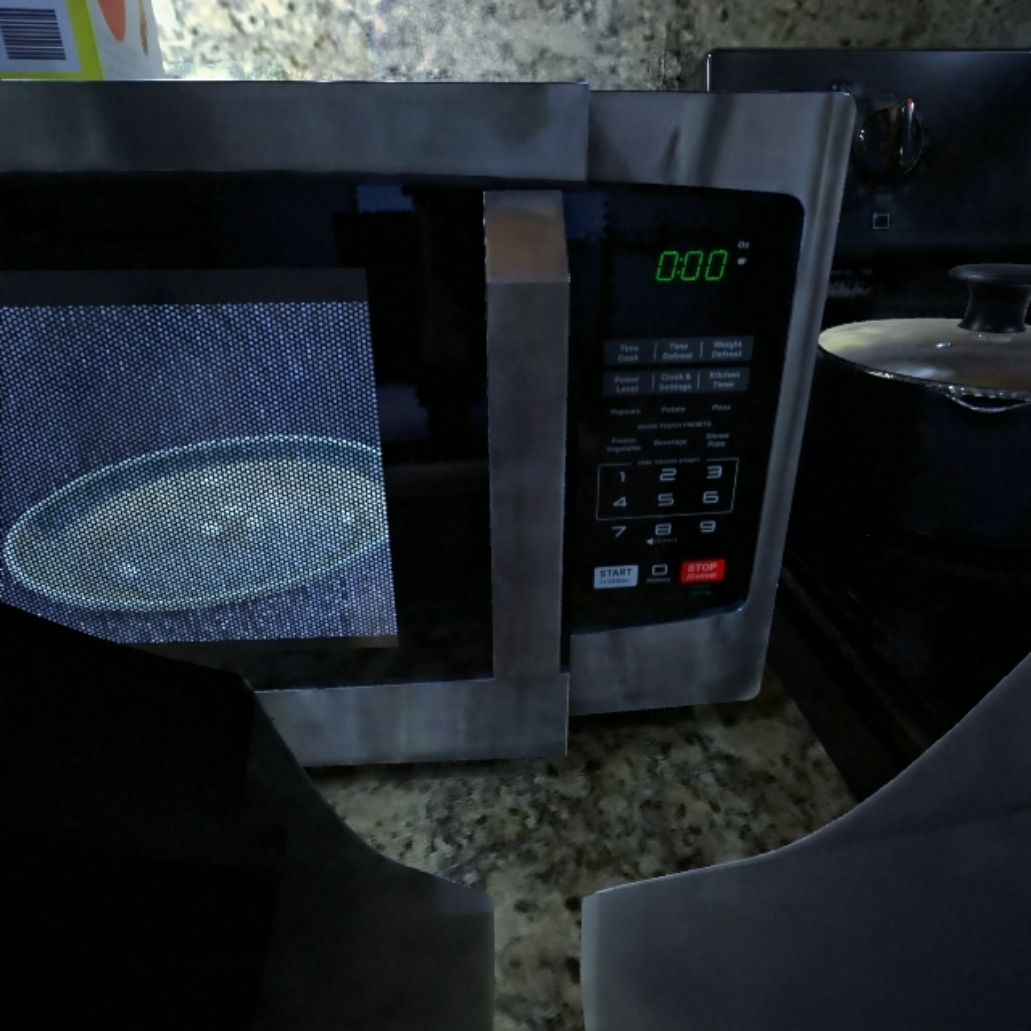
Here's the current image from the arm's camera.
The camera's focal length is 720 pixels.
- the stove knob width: 5.0cm
